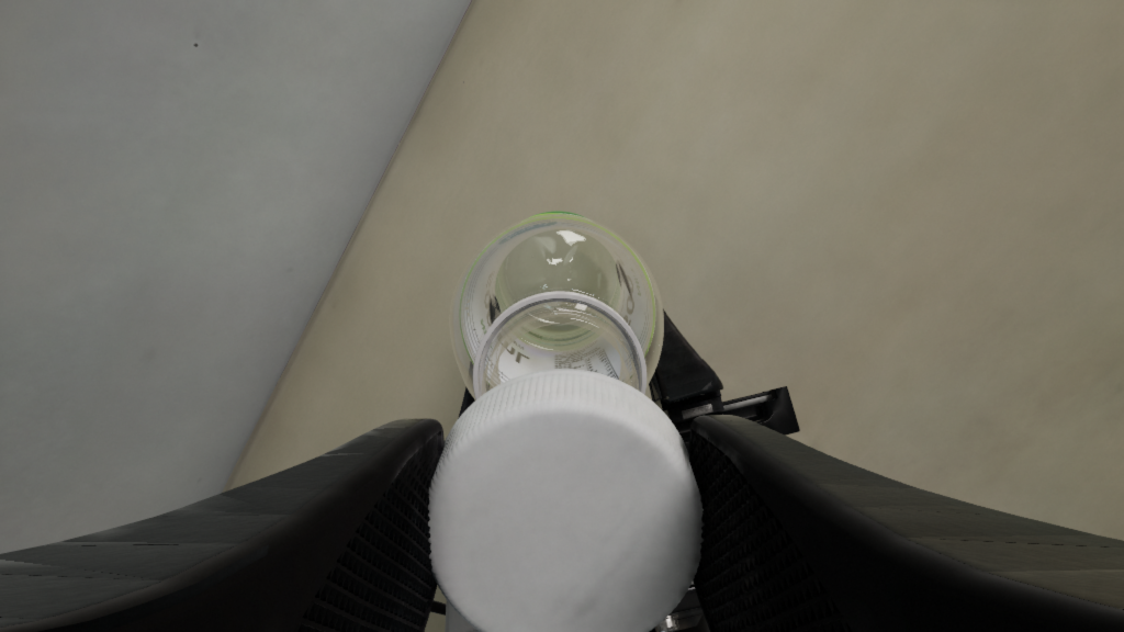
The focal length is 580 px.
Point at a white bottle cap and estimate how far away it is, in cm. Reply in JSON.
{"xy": [563, 519], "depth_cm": 7.9}
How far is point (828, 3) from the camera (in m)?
0.310
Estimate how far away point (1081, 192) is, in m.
0.264
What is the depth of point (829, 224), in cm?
31.5
